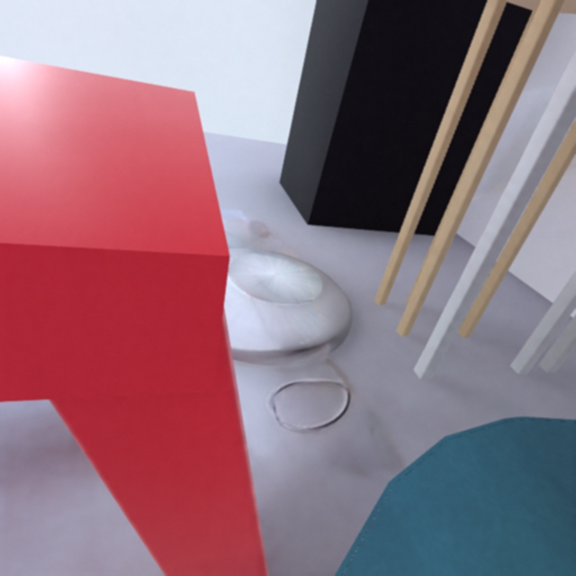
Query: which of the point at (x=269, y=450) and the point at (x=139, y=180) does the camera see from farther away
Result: The point at (x=269, y=450)
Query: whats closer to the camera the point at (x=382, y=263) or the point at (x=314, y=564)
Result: The point at (x=314, y=564)
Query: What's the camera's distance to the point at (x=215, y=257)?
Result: 3.7 in
